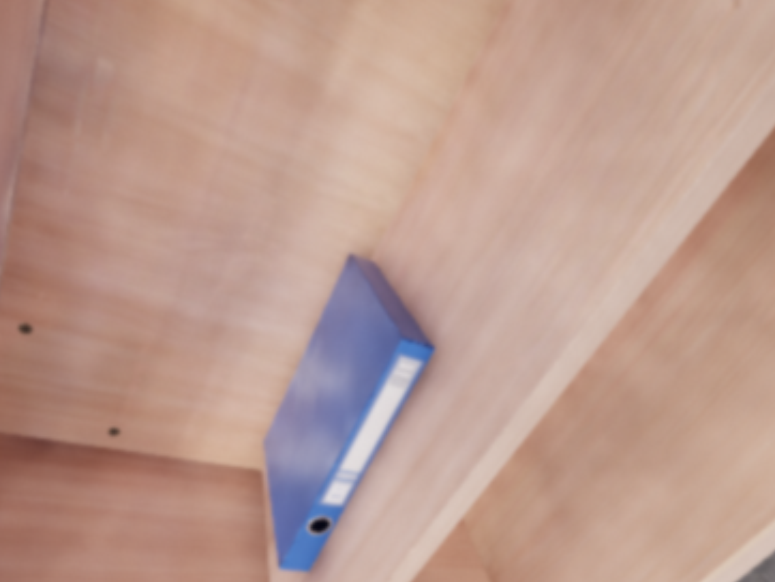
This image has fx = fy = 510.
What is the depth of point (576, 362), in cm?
35.8
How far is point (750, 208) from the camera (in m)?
0.677
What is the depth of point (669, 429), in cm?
69.5
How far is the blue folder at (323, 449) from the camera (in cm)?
59.6
